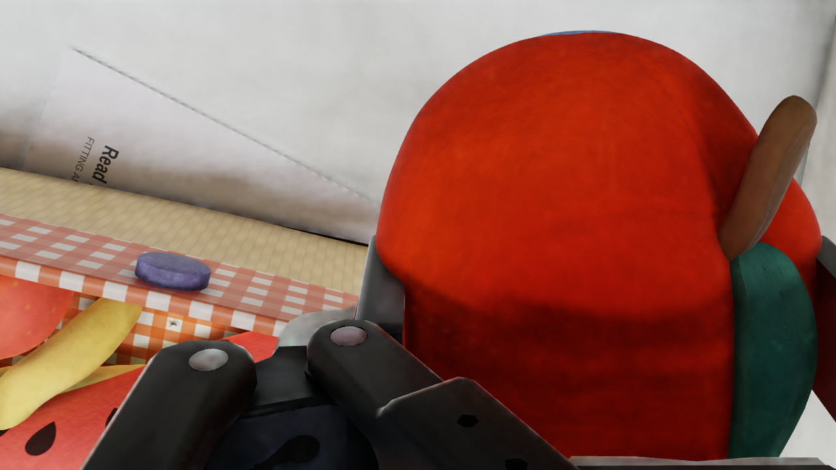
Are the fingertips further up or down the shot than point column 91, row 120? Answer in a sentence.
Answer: The fingertips are further down in the shot.
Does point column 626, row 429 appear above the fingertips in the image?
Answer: No.
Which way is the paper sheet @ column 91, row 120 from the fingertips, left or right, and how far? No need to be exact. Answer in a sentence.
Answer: Taken left-right from the claw, the paper sheet is located 0.15 m to the left.
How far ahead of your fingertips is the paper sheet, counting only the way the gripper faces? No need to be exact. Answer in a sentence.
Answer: The axial distance from the jaws to the paper sheet is 0.13 m.
